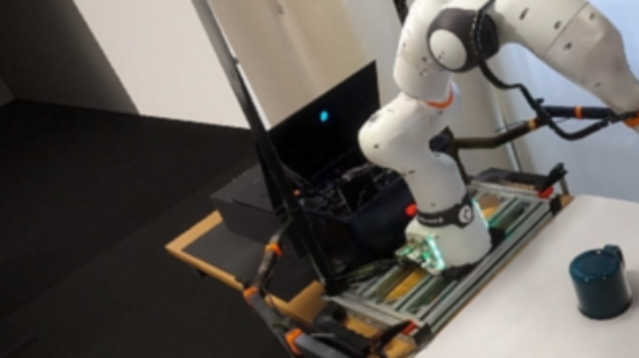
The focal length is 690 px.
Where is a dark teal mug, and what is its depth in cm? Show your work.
Location: (591, 287)
Edge pixels: (592, 250), (609, 318)
Span in pixels = sqrt((609 - 592)^2 + (318 - 250)^2) = 70 px
Physical span: about 12.9 cm
Depth = focal length * physical span / span in pixels = 690 * 12.9 / 70 = 127.2 cm
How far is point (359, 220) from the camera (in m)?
1.559
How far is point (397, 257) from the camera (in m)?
1.530
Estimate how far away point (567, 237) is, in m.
1.527
